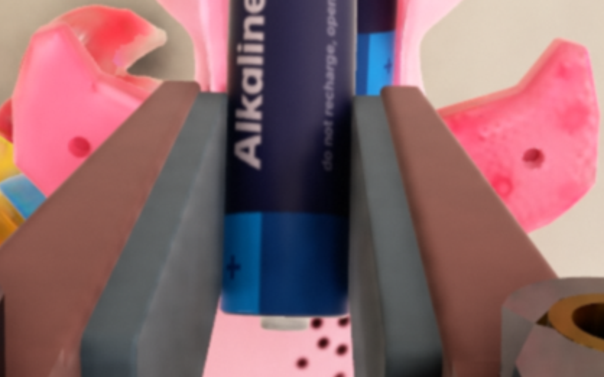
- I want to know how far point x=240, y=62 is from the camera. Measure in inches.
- 4.2 in
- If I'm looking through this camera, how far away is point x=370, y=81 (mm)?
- 164 mm
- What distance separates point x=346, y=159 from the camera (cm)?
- 10.7 cm
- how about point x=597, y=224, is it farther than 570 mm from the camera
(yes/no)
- no
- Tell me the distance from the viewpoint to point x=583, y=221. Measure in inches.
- 13.0 in
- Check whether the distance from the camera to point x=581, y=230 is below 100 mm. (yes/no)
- no
